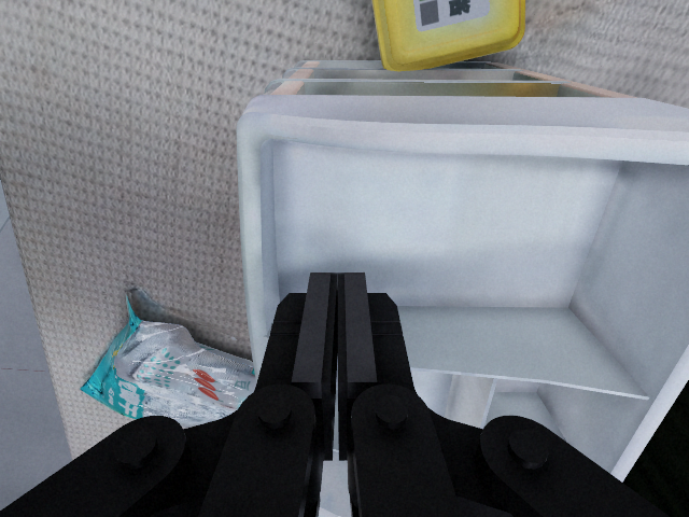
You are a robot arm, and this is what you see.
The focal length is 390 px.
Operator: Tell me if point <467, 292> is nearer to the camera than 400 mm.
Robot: yes
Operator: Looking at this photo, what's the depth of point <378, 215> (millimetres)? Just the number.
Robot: 163
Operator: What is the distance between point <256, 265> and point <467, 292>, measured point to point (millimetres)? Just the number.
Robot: 97
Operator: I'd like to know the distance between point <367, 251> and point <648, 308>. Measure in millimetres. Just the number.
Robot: 105
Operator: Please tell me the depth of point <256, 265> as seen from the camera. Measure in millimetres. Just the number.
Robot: 149
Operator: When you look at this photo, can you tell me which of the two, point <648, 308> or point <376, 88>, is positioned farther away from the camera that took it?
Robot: point <376, 88>
